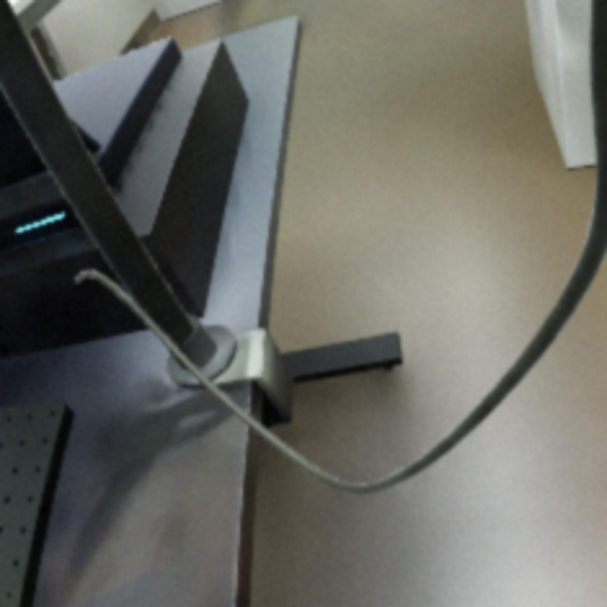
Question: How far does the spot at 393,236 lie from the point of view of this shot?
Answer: 164.6 cm

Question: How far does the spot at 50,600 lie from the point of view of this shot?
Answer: 36.7 cm

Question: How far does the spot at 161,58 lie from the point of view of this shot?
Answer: 60.7 cm

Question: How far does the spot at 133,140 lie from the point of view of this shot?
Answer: 53.0 cm

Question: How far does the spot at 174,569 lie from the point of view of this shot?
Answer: 35.8 cm

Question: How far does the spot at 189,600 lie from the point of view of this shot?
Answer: 34.0 cm

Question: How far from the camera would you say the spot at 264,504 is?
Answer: 123.1 cm

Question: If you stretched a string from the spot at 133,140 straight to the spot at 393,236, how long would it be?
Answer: 118.6 cm

